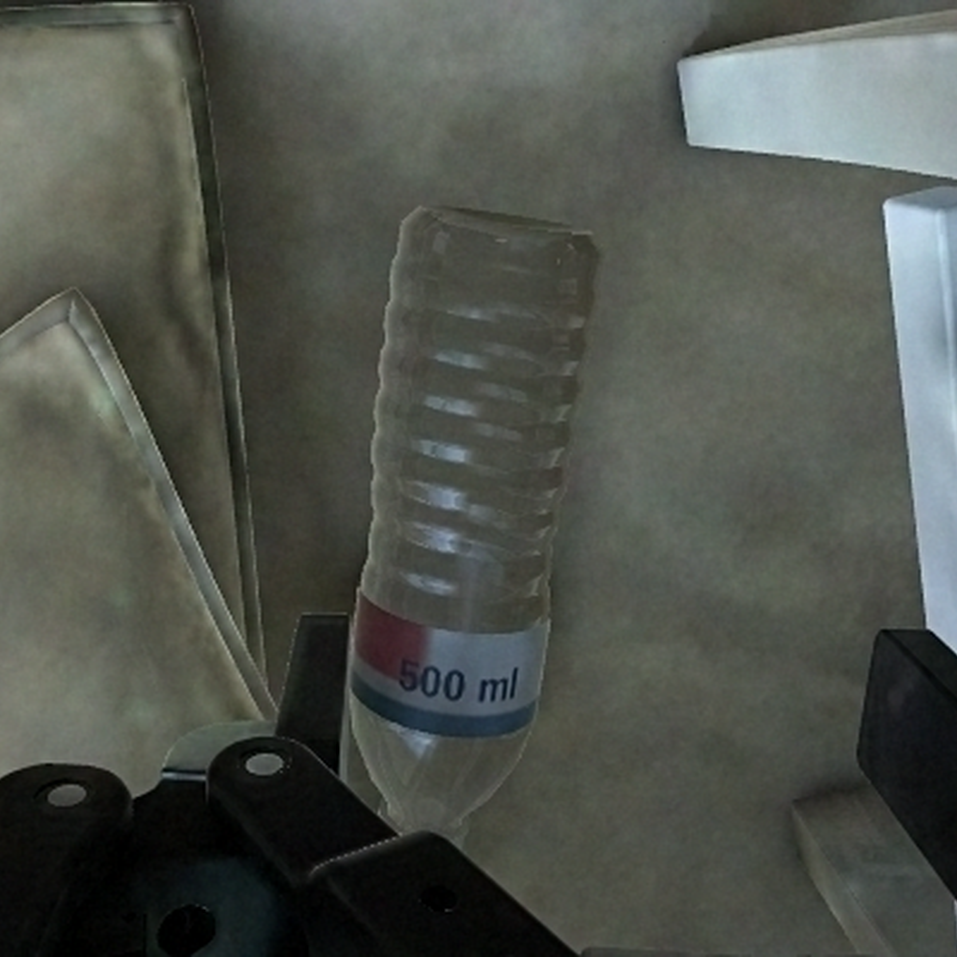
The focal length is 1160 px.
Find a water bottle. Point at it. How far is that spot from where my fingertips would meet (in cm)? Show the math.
Where the fingertips would meet: at (592, 661), depth ≈ 16.9 cm
Water bottle: at (484, 522), depth ≈ 32.7 cm
Forward = object depth − fingertip depth = 32.7 − 16.9 = 15.8 cm
Right of the fingertips ≈ 0.2 cm
Down from the fingertips ≈ -1.4 cm
Straight-line distance = √(forward² + right² + down²) = √(15.8² + 0.2² + (-1.4)²) = 15.9 cm
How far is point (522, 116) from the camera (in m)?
0.354
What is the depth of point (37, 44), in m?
0.295
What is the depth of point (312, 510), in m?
0.395
